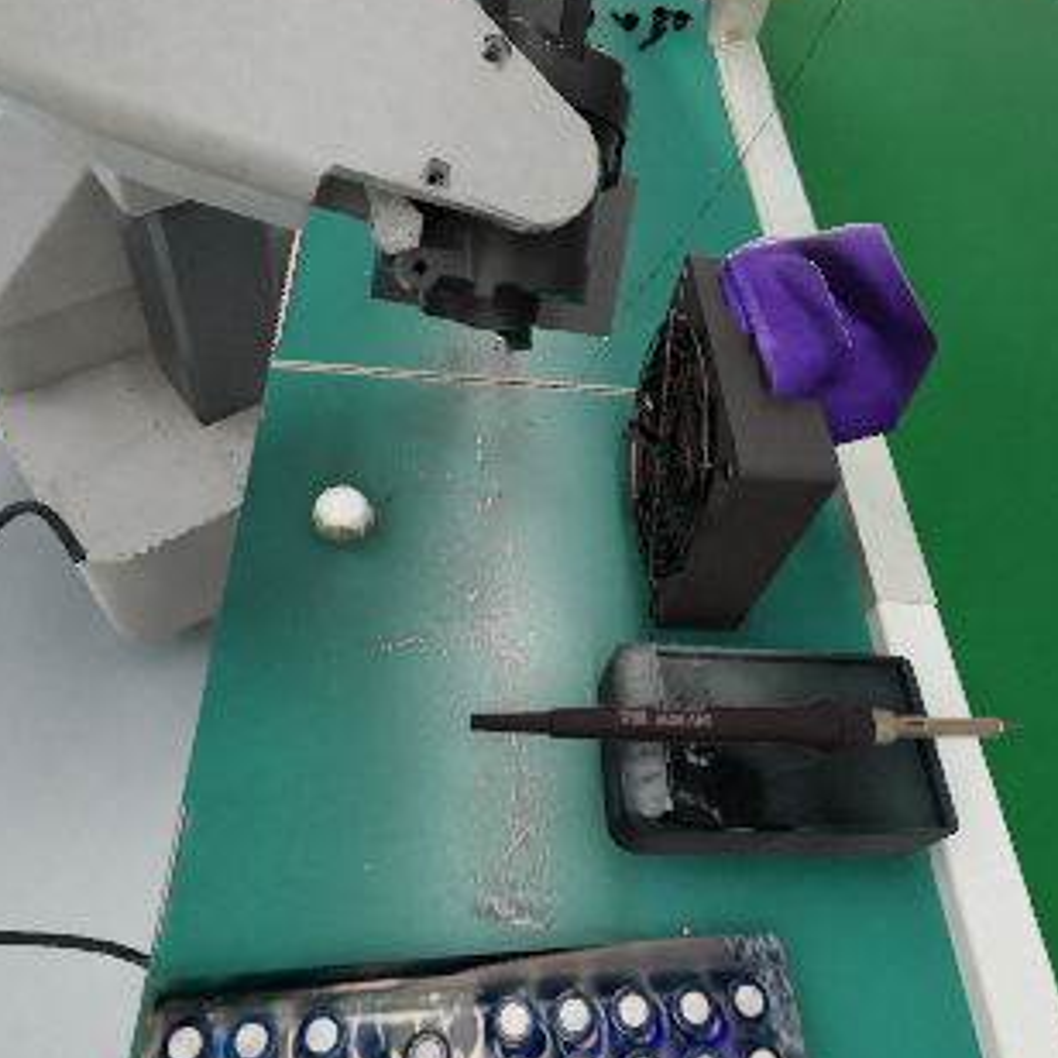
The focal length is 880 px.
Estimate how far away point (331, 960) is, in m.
0.312
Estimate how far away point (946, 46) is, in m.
0.782
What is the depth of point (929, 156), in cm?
67.3
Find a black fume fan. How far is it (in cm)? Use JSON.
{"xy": [712, 427], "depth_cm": 36.4}
